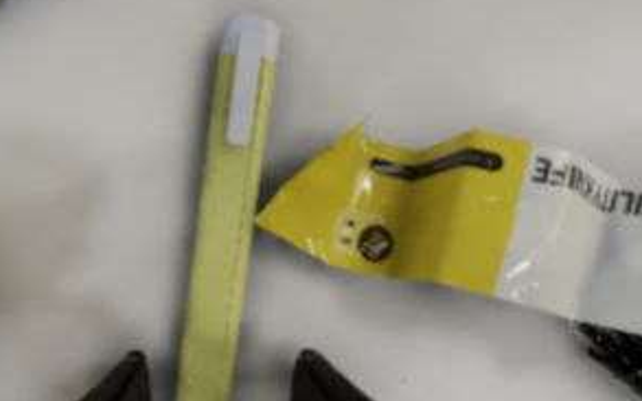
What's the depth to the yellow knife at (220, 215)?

Depth: 110 millimetres.

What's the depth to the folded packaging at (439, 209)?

Depth: 118 millimetres.

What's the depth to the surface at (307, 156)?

Depth: 130 millimetres.

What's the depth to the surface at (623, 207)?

Depth: 130 millimetres.

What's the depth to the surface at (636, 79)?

Depth: 163 millimetres.

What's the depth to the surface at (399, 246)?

Depth: 130 millimetres.

